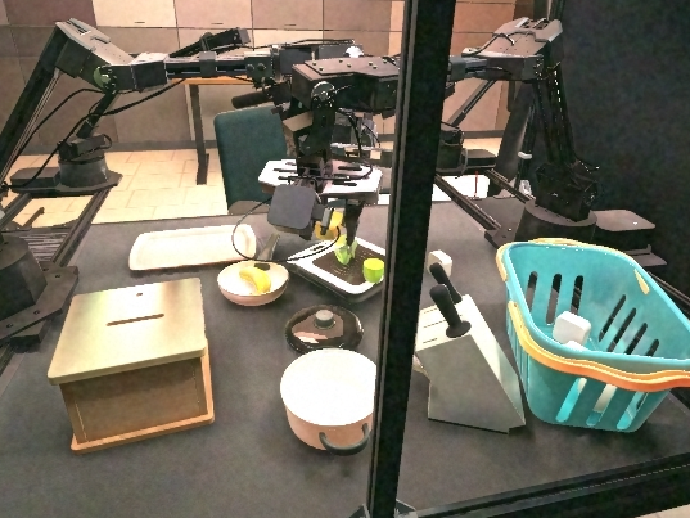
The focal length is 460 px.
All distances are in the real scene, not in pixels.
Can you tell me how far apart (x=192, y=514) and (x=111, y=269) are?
1.693ft

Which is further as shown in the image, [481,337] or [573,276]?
[573,276]

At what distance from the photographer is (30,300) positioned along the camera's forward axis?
0.67 m

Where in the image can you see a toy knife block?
(494, 393)

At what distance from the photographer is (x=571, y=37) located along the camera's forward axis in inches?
37.72

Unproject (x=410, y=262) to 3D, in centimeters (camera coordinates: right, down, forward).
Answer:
(4.1, 0.2, 29.0)

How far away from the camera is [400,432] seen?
35.8 centimetres

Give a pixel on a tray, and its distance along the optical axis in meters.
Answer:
[197,250], 0.896 meters

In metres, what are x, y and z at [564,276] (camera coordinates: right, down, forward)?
(0.320, 0.024, 0.679)

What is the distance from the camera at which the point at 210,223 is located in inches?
39.69

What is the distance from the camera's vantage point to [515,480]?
19.63 inches

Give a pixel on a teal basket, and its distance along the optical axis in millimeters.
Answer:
[539, 359], 478 millimeters

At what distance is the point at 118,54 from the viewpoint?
566 mm

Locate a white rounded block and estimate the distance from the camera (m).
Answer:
(569, 332), 0.664 m

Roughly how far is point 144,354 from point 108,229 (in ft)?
1.93

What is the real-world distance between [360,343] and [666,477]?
1.220 feet

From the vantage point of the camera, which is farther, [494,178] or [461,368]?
[494,178]

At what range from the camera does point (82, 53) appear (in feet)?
1.66

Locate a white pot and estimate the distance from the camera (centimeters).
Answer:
(330,401), 57.8 centimeters

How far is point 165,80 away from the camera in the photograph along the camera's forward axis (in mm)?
555

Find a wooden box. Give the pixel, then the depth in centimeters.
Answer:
[145,392], 50.4 centimeters

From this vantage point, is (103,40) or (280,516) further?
(103,40)

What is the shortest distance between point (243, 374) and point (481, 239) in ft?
1.90
